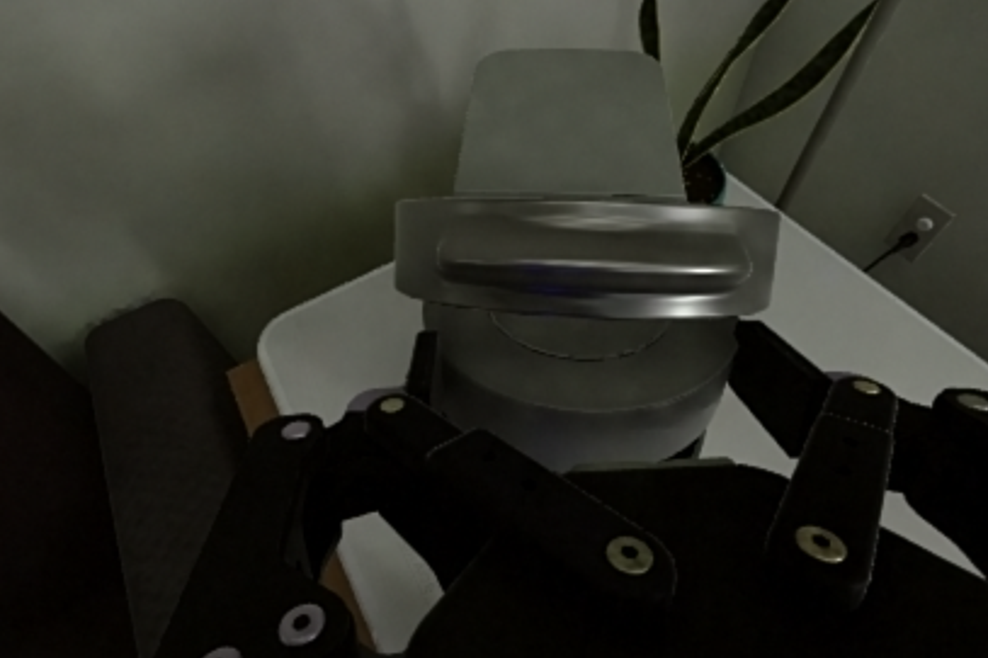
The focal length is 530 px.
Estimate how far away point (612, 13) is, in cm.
79.6
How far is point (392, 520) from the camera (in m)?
0.111
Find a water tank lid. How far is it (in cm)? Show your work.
Position in the image: (564, 93)
Opposite edges: (466, 118), (672, 124)
Apparent size = √((672 − 466)² + (124 − 118)²) = 206 px
Real size ≈ 10.9 cm
Distance from the camera = focal length × real size / apparent size = 530 × 10.9 / 206 = 28.0 cm
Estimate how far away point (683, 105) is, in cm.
104.8
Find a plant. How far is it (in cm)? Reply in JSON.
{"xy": [700, 190], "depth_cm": 53.9}
